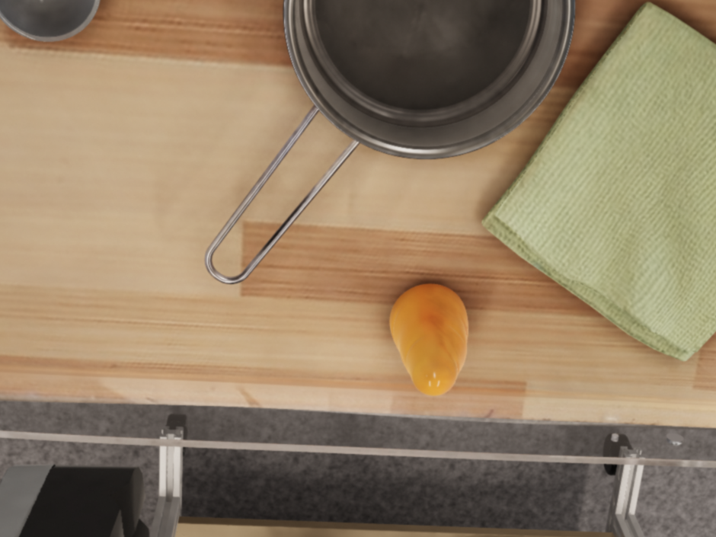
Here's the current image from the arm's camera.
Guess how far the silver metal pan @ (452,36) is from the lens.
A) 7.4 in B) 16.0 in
B)

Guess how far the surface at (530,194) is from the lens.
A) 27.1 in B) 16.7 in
B)

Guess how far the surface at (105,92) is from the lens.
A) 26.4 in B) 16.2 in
B)

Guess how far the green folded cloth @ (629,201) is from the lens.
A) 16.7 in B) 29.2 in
A)

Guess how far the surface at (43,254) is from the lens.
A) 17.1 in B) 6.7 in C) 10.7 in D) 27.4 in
A)

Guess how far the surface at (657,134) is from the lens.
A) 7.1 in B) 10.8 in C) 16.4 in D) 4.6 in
C)

